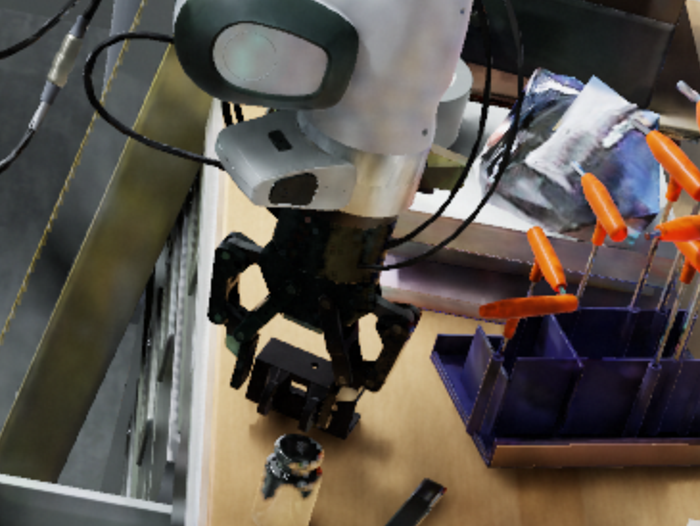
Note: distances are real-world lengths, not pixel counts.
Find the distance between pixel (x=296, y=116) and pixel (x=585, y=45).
~0.53 m.
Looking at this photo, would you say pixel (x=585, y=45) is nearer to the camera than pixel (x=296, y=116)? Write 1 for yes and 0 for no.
0
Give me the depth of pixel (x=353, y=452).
~1.80 m.
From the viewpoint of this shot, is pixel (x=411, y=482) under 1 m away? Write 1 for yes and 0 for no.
0
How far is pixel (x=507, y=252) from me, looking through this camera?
~1.96 m.
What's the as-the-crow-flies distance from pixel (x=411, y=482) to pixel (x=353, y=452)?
~0.05 m.
